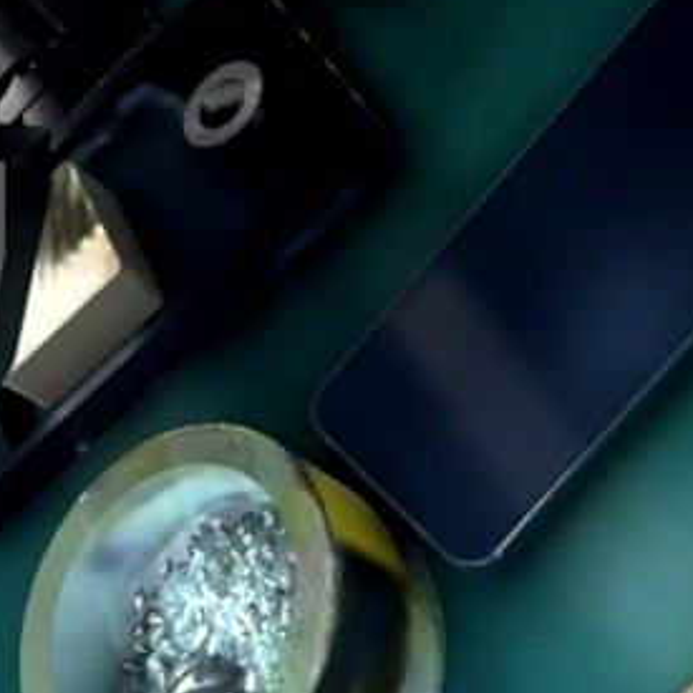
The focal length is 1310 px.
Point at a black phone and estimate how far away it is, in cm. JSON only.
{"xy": [595, 238], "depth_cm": 30.5}
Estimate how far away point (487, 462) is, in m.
0.300
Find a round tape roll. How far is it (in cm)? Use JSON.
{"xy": [220, 553], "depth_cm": 34.1}
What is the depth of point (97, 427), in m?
0.395
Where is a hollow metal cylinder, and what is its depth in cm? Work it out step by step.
Pixel: (250, 134)
Edge pixels: (204, 153), (274, 83)
Apparent span = √((274 − 204)² + (153 − 83)²) = 99 px
Physical span ≈ 2.9 cm
Depth = focal length × physical span ÷ apparent span = 1310 × 2.9 ÷ 99 = 38.4 cm
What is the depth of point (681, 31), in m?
0.313
